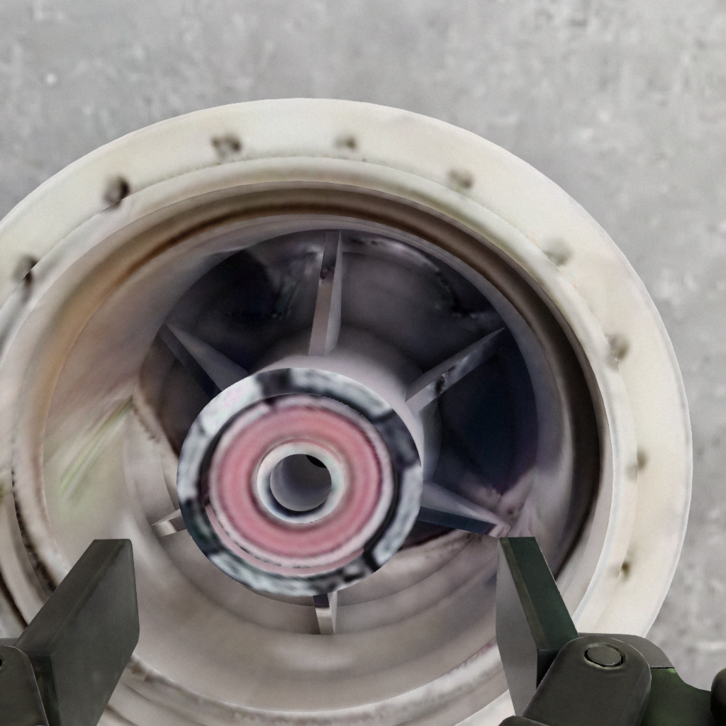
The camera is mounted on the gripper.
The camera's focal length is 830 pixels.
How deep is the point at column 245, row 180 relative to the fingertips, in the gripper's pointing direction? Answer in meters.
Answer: 0.018 m
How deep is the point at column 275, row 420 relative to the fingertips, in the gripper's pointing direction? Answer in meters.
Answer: 0.009 m
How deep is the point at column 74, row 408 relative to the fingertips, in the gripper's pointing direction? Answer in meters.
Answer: 0.035 m
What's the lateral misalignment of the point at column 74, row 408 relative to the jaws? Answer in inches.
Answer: left: 2.3 in
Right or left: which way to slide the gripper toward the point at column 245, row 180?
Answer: left
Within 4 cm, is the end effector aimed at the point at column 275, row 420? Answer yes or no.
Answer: yes
